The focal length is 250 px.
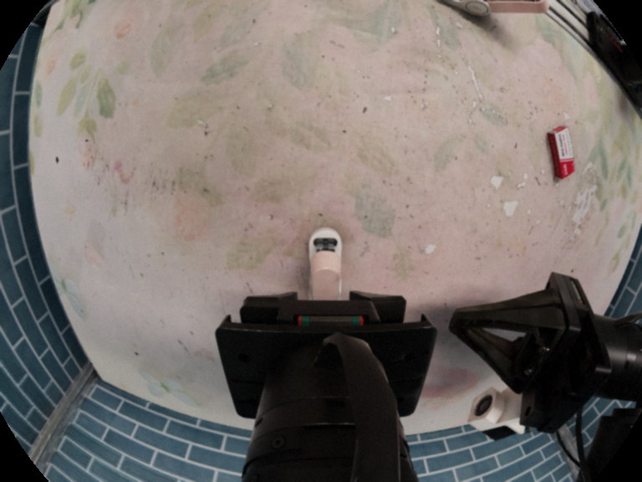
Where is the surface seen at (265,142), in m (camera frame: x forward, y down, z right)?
(0.182, -0.077, -0.043)

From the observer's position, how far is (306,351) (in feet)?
0.307

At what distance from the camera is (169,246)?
215 millimetres

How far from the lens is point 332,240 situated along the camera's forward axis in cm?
20.3

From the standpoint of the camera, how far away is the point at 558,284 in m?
0.115

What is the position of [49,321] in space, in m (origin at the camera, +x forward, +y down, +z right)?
(0.263, 0.159, -0.535)

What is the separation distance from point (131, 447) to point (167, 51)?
0.616 m

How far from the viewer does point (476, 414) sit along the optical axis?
15.4cm

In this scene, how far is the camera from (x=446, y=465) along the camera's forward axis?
322 mm

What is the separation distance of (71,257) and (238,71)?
0.325 metres

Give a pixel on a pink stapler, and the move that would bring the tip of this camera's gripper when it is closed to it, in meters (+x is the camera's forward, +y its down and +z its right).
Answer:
[321, 262], offset (-0.037, -0.034, -0.002)

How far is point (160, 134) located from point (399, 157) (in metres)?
0.205

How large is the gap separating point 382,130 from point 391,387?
17.5 centimetres

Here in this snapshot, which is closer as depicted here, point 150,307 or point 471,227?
point 471,227

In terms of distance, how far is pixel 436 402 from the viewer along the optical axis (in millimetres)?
324

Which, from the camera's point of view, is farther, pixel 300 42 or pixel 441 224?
pixel 441 224

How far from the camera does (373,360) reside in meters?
0.049

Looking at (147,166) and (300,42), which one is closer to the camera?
(300,42)
